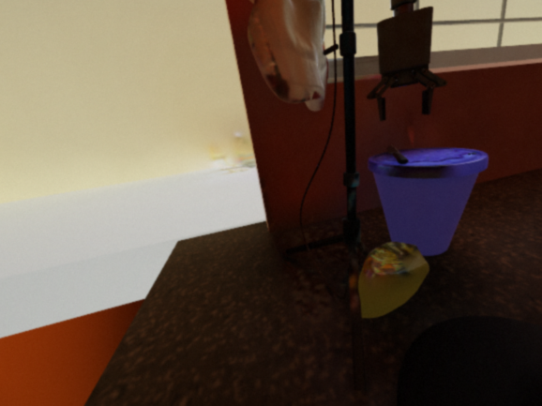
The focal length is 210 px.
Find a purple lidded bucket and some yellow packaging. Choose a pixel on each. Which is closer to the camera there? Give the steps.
Purple lidded bucket: at (433, 224), depth ≈ 43.9 cm
Yellow packaging: at (380, 281), depth ≈ 29.0 cm
Depths: 29.0 < 43.9
Closer: yellow packaging
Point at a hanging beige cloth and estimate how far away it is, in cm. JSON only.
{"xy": [282, 44], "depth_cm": 40.2}
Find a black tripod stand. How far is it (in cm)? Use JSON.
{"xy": [350, 236], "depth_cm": 39.0}
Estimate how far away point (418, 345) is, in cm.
28.0
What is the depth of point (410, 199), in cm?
43.1
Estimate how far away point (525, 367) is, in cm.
22.5
